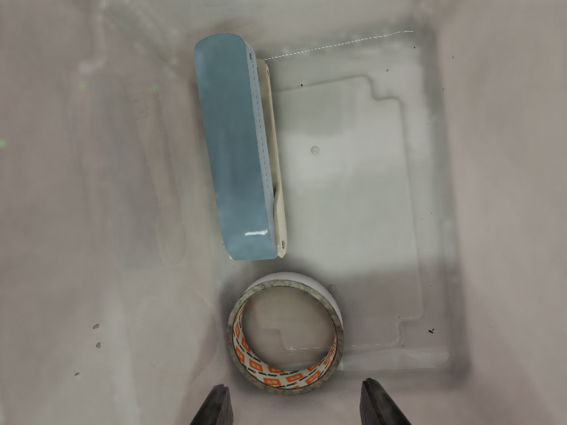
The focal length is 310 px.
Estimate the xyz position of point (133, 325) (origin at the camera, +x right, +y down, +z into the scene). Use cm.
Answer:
(-7.7, 5.8, 16.0)

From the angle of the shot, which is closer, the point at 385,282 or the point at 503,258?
the point at 503,258

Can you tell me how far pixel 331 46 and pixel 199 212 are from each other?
164 mm

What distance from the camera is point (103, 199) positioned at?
0.495 feet

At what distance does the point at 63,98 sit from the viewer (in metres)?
0.138

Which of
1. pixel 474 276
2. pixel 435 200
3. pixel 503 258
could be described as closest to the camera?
pixel 503 258

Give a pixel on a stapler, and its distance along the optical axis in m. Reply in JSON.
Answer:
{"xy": [258, 212], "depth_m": 0.199}

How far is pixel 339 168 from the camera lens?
0.802 ft

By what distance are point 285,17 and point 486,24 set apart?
11.8cm

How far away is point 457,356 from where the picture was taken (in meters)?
0.241

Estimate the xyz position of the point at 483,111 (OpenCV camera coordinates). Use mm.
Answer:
(112, -57, 175)

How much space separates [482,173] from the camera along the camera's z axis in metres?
0.184

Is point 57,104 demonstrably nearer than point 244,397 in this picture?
Yes

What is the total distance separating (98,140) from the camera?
0.497 ft

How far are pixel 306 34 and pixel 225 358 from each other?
26.2 cm

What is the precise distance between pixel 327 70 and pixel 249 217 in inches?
5.29

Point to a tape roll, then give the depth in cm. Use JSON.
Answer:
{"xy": [240, 352], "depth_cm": 24.7}

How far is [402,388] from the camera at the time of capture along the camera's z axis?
0.796ft

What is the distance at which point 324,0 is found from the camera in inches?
7.69
